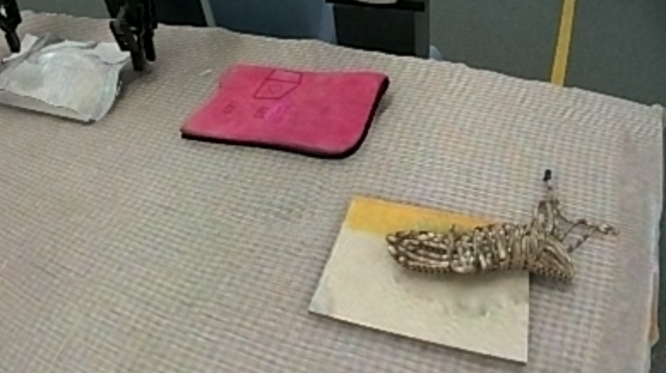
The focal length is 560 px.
Actual length of the pink cloth at (243, 96), please. In cm, please.

Approx. 23.3 cm

How far is the translucent plastic bag at (88, 113) from where the picture was taken in cm?

Approx. 78.2 cm

